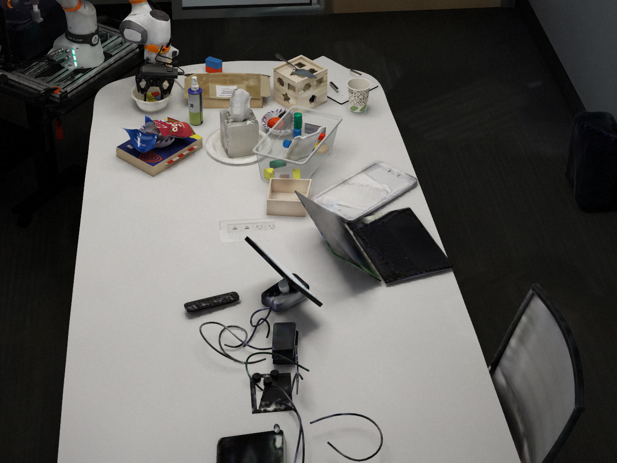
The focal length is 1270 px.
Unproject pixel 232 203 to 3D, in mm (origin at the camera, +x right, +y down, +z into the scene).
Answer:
(-252, -94, 4219)

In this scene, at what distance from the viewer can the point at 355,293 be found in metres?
3.86

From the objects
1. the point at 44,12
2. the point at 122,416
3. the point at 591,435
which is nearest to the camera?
the point at 122,416

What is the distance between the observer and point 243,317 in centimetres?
376.2

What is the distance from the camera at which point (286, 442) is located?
11.007ft

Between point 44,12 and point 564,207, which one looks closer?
point 44,12

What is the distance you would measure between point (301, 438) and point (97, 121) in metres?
1.72

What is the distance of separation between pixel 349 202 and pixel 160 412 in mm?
1102

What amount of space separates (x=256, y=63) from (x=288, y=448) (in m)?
2.03

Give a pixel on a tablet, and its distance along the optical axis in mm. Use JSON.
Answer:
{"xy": [288, 286], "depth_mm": 3780}

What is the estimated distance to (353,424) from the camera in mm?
3423

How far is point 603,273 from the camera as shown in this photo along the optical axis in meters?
5.18

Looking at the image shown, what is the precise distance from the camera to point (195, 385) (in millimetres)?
3534

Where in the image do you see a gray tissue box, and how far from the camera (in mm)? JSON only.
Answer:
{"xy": [242, 135], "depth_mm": 4381}

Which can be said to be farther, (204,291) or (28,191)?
(28,191)

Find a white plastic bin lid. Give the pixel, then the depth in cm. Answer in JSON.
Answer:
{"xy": [365, 197], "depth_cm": 423.0}

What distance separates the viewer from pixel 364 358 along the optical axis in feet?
11.90

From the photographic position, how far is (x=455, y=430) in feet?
11.19

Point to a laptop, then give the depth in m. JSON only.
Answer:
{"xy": [390, 237], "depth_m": 4.057}

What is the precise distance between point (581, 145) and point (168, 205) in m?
2.04

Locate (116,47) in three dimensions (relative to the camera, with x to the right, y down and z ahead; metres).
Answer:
(-0.757, -0.722, 5.009)
